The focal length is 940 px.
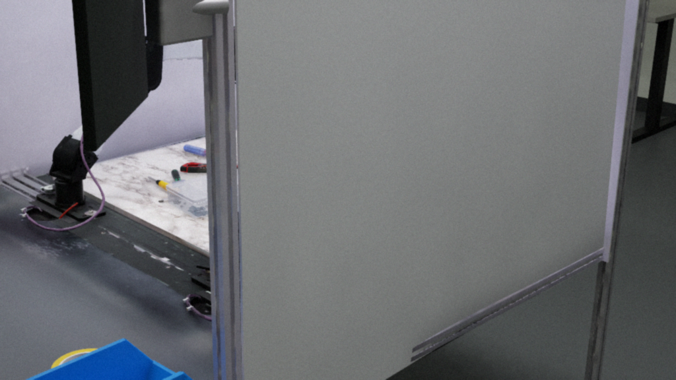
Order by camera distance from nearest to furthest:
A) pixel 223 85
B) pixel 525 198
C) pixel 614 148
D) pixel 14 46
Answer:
pixel 223 85 < pixel 525 198 < pixel 614 148 < pixel 14 46

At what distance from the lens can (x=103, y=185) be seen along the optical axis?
7.634 feet

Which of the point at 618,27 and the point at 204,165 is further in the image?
the point at 204,165

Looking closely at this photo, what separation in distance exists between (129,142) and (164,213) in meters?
0.52

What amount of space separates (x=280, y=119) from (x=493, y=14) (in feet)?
1.65

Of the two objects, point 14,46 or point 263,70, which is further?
point 14,46

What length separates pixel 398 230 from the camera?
1.56 meters

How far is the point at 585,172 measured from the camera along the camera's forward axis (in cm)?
198.1

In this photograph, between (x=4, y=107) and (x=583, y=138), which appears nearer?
(x=583, y=138)

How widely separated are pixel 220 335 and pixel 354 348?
0.949 feet

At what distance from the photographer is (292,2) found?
4.134 ft

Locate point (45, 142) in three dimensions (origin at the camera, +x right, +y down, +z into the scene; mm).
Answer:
(-752, -123, 2425)

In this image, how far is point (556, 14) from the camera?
175.2 centimetres

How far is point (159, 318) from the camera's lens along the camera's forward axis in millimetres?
1681

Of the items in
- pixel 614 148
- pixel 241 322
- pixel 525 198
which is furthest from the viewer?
pixel 614 148

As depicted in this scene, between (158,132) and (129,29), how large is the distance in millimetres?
1593

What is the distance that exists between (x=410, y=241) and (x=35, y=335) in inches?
26.16

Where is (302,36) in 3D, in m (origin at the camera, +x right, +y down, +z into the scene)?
(-0.049, -0.210, 1.289)

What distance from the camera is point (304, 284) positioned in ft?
4.67

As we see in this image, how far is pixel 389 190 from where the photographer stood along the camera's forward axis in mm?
1517

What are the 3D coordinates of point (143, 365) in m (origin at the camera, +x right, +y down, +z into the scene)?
(-0.293, 0.265, 1.420)

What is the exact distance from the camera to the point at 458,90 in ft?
5.21

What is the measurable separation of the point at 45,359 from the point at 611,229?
1.23 m
